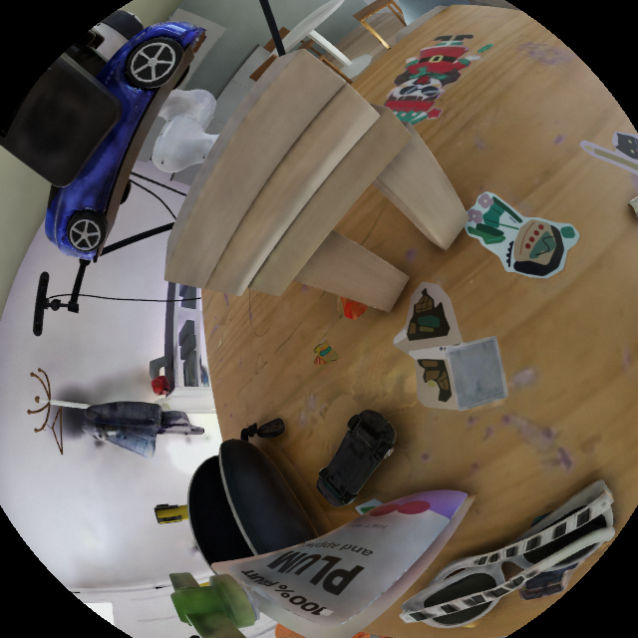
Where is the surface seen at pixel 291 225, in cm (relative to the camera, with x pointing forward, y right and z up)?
(7.5, -0.8, 2.9)

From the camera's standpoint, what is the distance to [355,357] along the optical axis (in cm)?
16.2

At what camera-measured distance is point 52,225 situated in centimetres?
3.6

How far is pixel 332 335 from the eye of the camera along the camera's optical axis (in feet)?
0.59

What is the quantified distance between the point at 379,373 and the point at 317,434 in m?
0.07

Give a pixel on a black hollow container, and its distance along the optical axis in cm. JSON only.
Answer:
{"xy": [249, 496], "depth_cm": 14.2}

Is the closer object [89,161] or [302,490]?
[89,161]

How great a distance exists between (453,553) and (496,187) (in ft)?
0.68

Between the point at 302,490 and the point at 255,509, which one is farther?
the point at 302,490

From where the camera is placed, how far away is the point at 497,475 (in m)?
0.09

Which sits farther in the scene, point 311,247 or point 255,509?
point 255,509

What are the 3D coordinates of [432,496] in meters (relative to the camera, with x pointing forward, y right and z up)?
(0.097, 0.056, -0.089)

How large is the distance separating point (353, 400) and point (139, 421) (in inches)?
75.03

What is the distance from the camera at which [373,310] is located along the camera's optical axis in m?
0.16

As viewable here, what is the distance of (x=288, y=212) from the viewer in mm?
70

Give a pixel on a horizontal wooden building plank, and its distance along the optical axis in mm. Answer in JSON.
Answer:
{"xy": [289, 256], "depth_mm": 84}

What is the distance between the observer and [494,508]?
8.0cm

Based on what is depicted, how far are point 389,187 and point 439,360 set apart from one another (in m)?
0.09

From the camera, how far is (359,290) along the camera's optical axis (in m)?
0.12
